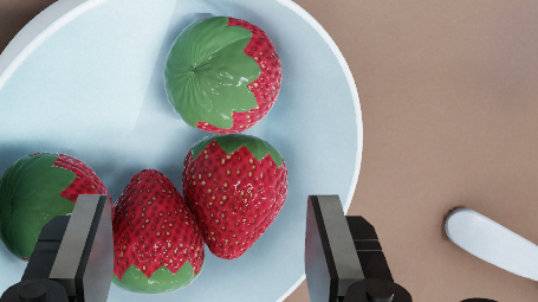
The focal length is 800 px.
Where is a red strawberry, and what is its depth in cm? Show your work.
Pixel: (226, 181)
Endpoints: (190, 211), (285, 167)
Span in the image = √((285 - 190)² + (211 - 167)²) = 105 px
Physical span ≈ 3.3 cm
Distance = focal length · physical span / span in the image = 800 · 3.3 / 105 = 25.1 cm
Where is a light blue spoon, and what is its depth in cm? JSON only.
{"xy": [518, 258], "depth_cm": 34.3}
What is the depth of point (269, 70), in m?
0.233
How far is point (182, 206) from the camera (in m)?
0.254
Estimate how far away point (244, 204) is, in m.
0.246
